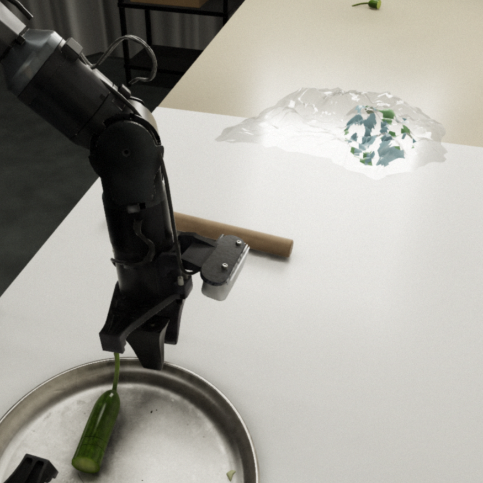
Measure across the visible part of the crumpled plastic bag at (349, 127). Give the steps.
Physical size ≈ 34.8 cm
Edge pixels: (267, 107), (447, 151)
Size in the image = √((447 - 267)² + (151 - 107)²) = 185 px
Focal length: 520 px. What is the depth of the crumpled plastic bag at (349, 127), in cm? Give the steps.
Depth = focal length × physical size / size in the image = 520 × 34.8 / 185 = 97.8 cm
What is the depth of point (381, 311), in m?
0.64
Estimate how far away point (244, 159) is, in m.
0.92
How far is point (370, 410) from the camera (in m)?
0.54
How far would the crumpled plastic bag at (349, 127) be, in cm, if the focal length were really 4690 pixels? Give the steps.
Depth = focal length × physical size / size in the image = 4690 × 34.8 / 185 = 882.2 cm
